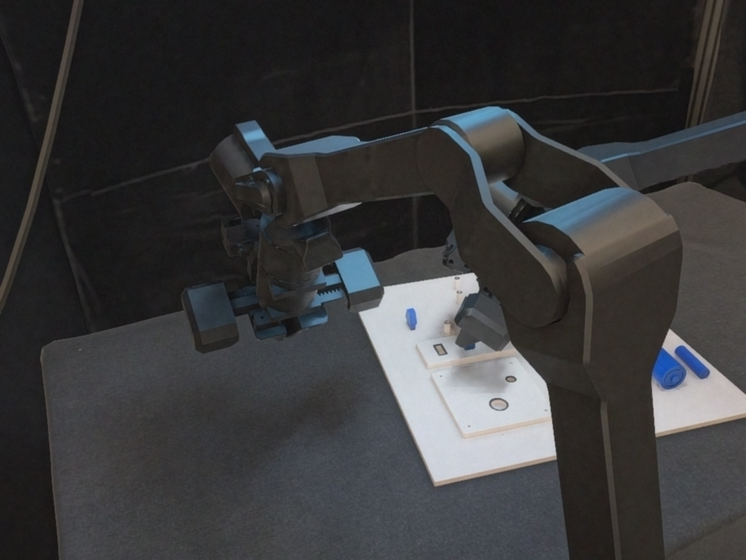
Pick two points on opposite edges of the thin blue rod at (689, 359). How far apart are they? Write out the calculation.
Physical span ~ 5.0 cm
Endpoints: (676, 347), (707, 376)
Span in the image = sqrt((707 - 676)**2 + (376 - 347)**2) = 42 px
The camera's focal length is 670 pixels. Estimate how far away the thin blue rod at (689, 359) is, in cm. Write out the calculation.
Distance = focal length * physical span / span in the image = 670 * 5.0 / 42 = 79.8 cm
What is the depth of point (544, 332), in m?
0.303
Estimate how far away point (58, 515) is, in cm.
65.4
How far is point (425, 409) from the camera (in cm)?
76.1
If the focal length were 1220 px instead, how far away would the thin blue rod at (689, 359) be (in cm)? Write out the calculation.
Distance = focal length * physical span / span in the image = 1220 * 5.0 / 42 = 145.2 cm
